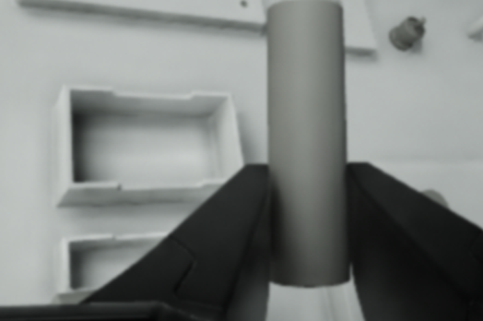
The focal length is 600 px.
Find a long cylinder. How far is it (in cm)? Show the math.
Position in the image: (316, 251)
Opposite edges: (267, 143), (346, 142)
Size in pixels = √((346 − 267)² + (143 − 142)²) = 79 px
Physical size ≈ 1.4 cm
Depth = focal length × physical size ÷ size in pixels = 600 × 1.4 ÷ 79 = 10.6 cm
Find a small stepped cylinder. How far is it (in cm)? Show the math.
Position in the image: (406, 28)
Opposite edges: (392, 45), (424, 18)
Size in pixels = √((424 − 392)² + (45 − 18)²) = 42 px
Physical size ≈ 2.3 cm
Depth = focal length × physical size ÷ size in pixels = 600 × 2.3 ÷ 42 = 32.9 cm
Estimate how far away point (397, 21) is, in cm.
34.5
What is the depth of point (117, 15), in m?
0.256
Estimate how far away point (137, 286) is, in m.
0.061
